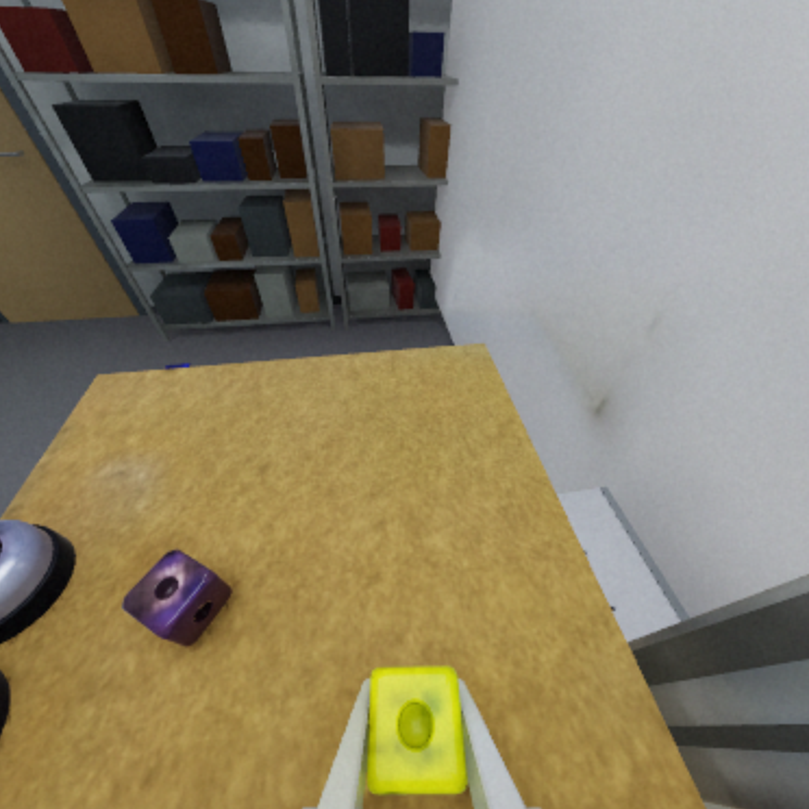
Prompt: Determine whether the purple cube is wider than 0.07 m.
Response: no

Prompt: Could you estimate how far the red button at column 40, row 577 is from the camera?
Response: 0.202 m

